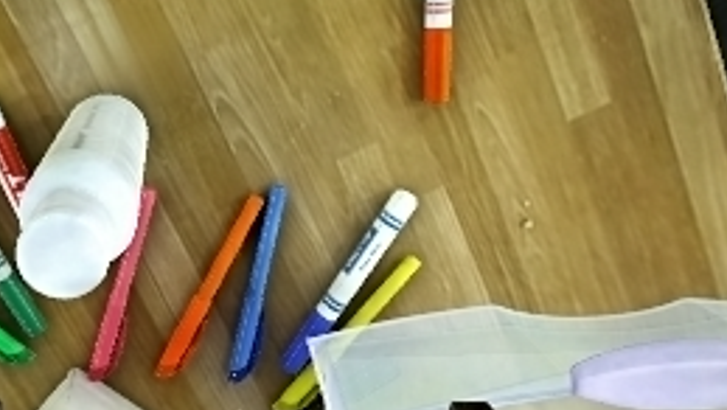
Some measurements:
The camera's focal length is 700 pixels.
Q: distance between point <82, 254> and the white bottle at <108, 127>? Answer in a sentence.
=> Taking depth into account, point <82, 254> and the white bottle at <108, 127> are 0.103m apart.
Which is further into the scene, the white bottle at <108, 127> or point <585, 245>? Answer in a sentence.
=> Of the white bottle at <108, 127> and point <585, 245>, the camera is farther from point <585, 245>.
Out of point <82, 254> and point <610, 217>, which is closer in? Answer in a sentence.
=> Of point <82, 254> and point <610, 217>, the shallower in depth is point <82, 254>.
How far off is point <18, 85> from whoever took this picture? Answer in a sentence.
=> From the viewpoint of this photo, point <18, 85> is 0.370m away.
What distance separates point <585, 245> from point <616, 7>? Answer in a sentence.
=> As the crow flies, point <585, 245> to point <616, 7> is 0.149m.
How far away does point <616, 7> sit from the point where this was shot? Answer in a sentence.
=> The camera sees point <616, 7> at a depth of 0.448m.
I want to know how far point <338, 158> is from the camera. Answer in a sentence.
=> The range from the camera to point <338, 158> is 0.437m.
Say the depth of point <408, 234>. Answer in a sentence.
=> The distance from the camera to point <408, 234> is 0.466m.
